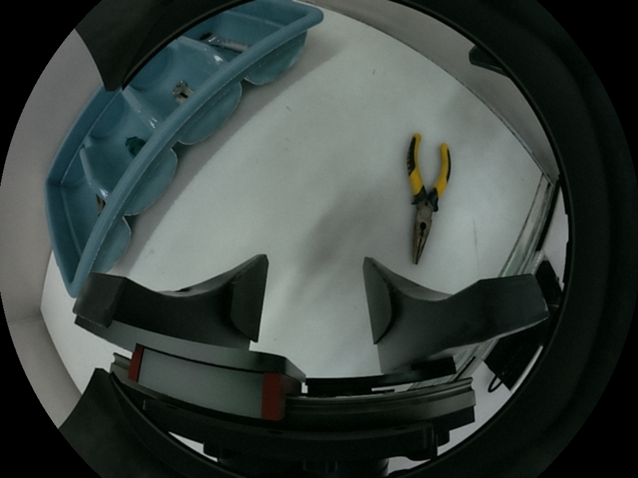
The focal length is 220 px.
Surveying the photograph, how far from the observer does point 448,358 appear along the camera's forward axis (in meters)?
0.071

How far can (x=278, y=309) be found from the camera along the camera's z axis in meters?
0.246

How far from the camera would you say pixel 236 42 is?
25.7 cm

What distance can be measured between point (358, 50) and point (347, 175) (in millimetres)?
245

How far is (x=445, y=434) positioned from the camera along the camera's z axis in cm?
2.9

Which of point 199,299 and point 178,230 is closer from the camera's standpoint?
point 199,299

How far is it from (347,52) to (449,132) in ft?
0.689

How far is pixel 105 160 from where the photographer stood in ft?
0.777

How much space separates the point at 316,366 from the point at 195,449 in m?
0.311

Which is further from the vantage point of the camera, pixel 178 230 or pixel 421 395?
pixel 178 230

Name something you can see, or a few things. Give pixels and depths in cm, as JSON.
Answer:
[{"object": "large silver ratchet wrench", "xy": [231, 43], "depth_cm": 25.7}]

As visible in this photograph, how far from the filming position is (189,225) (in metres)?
0.257

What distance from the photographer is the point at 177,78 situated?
0.277 meters

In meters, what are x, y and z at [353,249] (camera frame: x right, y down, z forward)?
(0.039, 0.012, 0.249)

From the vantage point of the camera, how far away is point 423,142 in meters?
0.258

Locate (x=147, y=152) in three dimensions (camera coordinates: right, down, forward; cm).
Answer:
(-17.4, -8.8, 16.7)

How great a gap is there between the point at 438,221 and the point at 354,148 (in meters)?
0.139

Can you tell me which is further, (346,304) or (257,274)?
(346,304)
